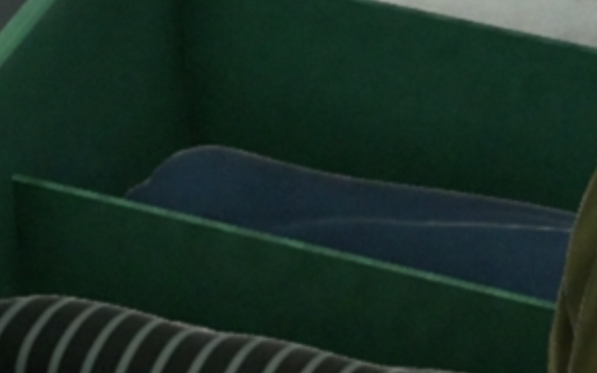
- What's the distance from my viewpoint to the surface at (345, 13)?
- 0.543 m.
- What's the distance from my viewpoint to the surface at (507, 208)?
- 0.525 m.
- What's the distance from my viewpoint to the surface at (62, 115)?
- 0.516 m.
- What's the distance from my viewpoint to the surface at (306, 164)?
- 0.560 m.
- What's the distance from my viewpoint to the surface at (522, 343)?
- 0.488 m.
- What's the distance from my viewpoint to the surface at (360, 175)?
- 0.557 m.
